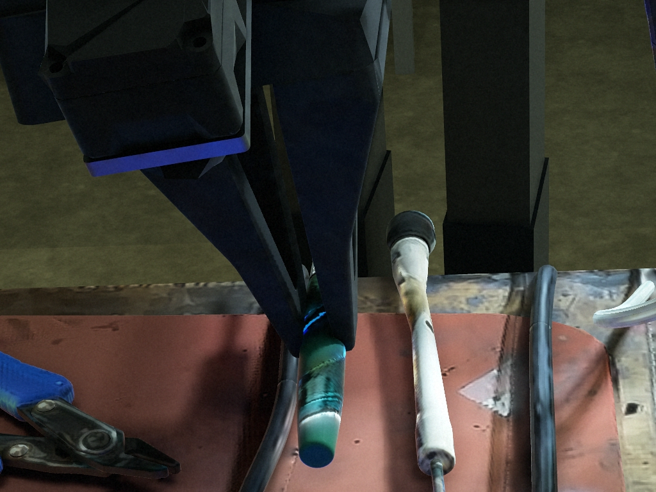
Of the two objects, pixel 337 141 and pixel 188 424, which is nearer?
pixel 337 141

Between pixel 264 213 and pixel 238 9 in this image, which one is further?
pixel 264 213

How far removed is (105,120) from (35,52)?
74 millimetres

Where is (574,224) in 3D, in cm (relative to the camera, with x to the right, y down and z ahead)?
(31.4, -2.7, 198.1)

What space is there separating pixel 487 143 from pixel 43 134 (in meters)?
1.56

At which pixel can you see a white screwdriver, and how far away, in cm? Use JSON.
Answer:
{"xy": [412, 254], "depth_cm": 40.0}

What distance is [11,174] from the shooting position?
220.1cm

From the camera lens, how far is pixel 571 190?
2.05 m

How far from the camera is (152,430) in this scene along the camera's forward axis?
365 mm

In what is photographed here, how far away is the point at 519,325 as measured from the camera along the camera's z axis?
390 millimetres

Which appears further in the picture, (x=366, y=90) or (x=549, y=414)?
(x=549, y=414)

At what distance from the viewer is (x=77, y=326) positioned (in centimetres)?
40.3

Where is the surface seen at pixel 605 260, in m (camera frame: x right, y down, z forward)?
(0.339, 0.018, 1.907)

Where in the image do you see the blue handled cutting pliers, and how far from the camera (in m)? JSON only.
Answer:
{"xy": [23, 394], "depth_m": 0.366}

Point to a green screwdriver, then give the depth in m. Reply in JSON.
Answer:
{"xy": [324, 372], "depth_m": 0.333}

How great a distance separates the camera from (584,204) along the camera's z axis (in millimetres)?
2021

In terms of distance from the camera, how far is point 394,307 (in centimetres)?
40.8

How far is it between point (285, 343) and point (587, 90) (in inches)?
78.70

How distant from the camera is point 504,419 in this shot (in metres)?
0.36

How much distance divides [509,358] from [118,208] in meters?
1.75
